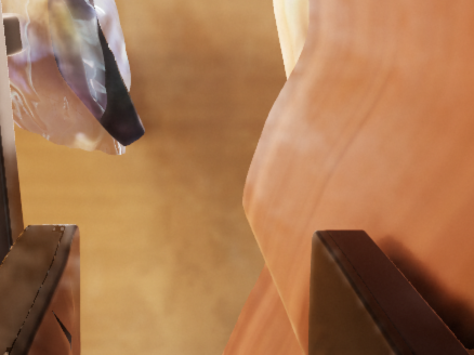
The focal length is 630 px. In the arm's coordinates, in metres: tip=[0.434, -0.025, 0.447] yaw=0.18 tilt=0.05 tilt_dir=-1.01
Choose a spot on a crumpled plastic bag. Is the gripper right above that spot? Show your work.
Crumpled plastic bag: at (79, 47)
Going straight down, the gripper lands at: (165, 29)
Error right in the image ≈ -0.056 m
Error up in the image ≈ -0.005 m
Image right, in the arm's axes = (cos(yaw), sin(yaw)) = (cos(0.18), sin(0.18)) = (0.984, 0.179)
Image up, in the arm's axes = (-sin(yaw), cos(yaw)) = (-0.179, 0.984)
Move = error right × image right + error up × image up = -0.056 × (0.984, 0.179) + (-0.005) × (-0.179, 0.984) = (-0.054, -0.015) m
Target = tip + move = (0.434, -0.025) + (-0.054, -0.015) = (0.380, -0.040) m
Distance to move = √((-0.054)² + (-0.015)²) = 0.056 m
Lined up (within 0.02 m)? 0.056 ≥ 0.02, so no
